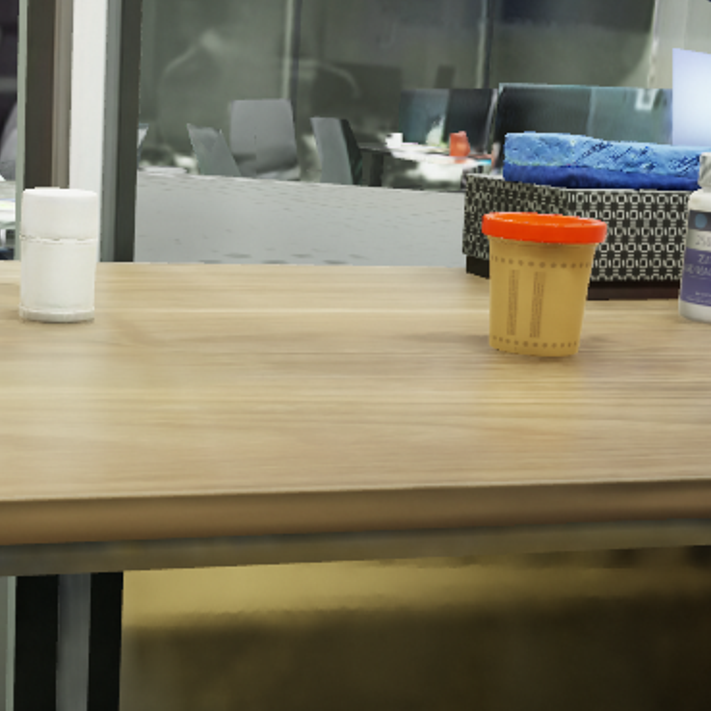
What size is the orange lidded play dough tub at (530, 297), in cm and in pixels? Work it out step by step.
True size ≈ 4.8 cm
Edges: (535, 356), (543, 242)
Size in the image = √((543 − 535)² + (356 − 242)²) = 114 px
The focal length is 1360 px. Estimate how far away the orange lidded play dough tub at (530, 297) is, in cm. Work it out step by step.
Distance = focal length × true size / size in the image = 1360 × 4.8 / 114 = 57.3 cm
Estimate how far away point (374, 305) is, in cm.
68.7
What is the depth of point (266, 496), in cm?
36.3
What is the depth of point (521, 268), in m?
0.559
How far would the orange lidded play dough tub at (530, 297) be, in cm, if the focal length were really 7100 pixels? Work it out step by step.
Distance = focal length × true size / size in the image = 7100 × 4.8 / 114 = 298.9 cm
